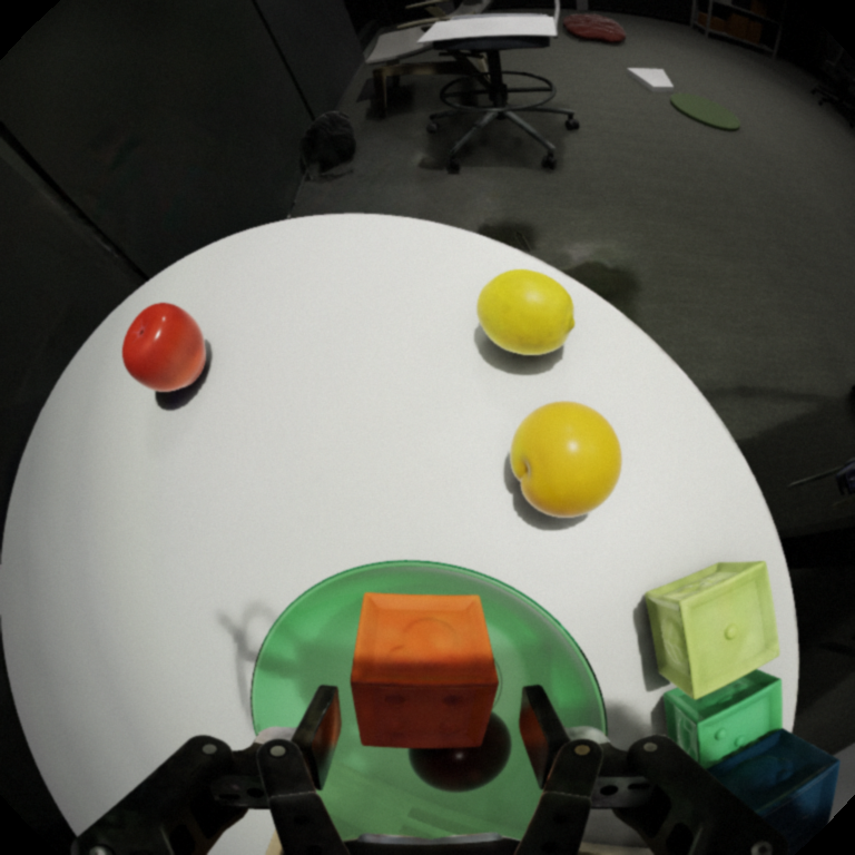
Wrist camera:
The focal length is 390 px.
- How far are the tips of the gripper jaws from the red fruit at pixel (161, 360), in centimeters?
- 29.5 centimeters
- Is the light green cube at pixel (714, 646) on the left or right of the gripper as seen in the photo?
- right
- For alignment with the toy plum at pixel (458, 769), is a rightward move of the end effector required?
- yes
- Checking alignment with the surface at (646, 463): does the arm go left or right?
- right
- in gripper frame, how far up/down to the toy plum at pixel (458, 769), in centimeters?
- 5.1 centimeters down
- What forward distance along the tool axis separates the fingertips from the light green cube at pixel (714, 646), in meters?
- 0.005 meters
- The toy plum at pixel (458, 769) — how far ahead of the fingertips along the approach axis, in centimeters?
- 0.9 centimeters
